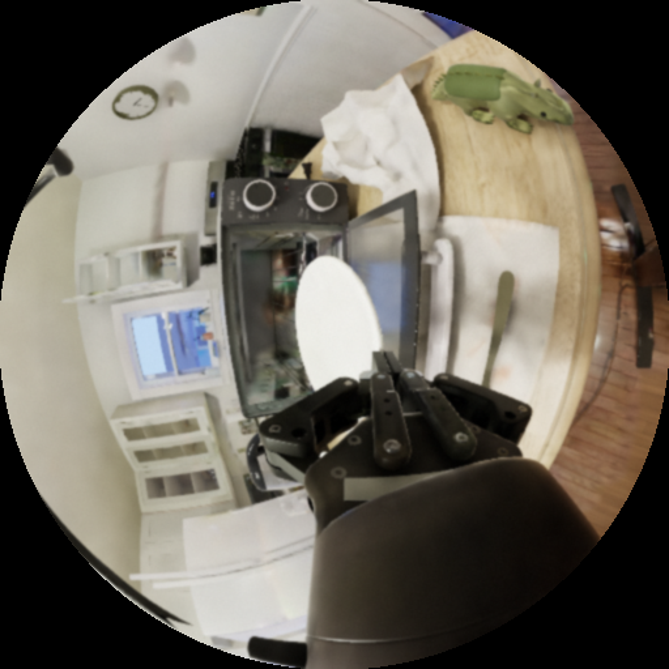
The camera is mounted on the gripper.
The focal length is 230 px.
**Question:** Note to self: check how much farther the crumpled white sheet at pixel (388, 158) is from the camera than the green toy at pixel (477, 114). I need it in cm. No need to be exact. Leave out the unit.
**Answer:** 10

**Question:** Note to self: check how much farther the surface at (276, 499) is from the camera than the fork at pixel (503, 284). I need it in cm. No need to be exact. Leave out the unit.
**Answer:** 117

**Question:** Note to self: check how much farther the surface at (548, 269) is from the camera than the surface at (384, 439). I need it in cm. No need to be exact. Leave out the unit.
**Answer:** 5

**Question:** Note to self: check how much farther the surface at (378, 145) is from the camera than the surface at (447, 165). I need it in cm. No need to be exact. Leave out the unit.
**Answer:** 4

**Question:** How far would I have to move to get from the surface at (276, 499) to the green toy at pixel (477, 114) in a straight line? I need it in cm. No need to be exact. Leave out the unit.
**Answer:** 194

